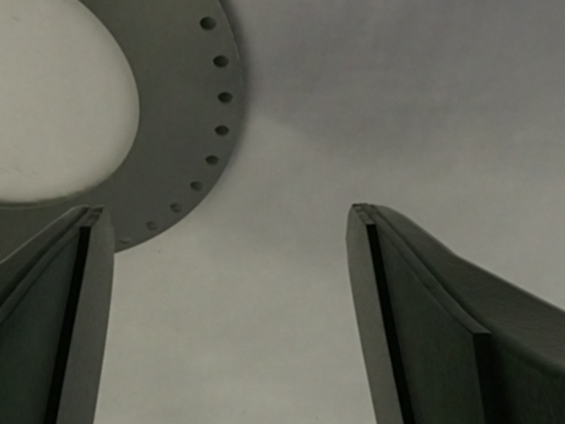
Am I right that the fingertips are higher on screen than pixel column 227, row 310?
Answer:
Yes.
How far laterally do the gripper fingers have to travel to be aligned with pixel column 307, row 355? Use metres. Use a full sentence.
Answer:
The side-to-side move that centers the gripper on pixel column 307, row 355 is 0.033m right.
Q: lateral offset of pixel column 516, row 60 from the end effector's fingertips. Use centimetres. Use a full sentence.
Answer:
The lateral offset of pixel column 516, row 60 from the gripper fingertips is 7.5cm right.
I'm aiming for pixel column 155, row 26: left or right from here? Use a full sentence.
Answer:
From the hand's current position, pixel column 155, row 26 is to the left.
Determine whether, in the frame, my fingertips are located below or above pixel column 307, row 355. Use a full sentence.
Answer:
The fingertips appear above pixel column 307, row 355 in the frame.
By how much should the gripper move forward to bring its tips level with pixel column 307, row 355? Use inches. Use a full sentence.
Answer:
Pixel column 307, row 355 lies ahead of the gripper tips, along the gripper axis, by 1.1in.
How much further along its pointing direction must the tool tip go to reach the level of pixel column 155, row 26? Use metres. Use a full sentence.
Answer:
Counting only the direction the gripper points, pixel column 155, row 26 is ahead of the jaw tips by 0.051m.
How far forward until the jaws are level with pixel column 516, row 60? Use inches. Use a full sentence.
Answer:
In the pointing direction, the distance still to close between the jaws and pixel column 516, row 60 is 2.0in.
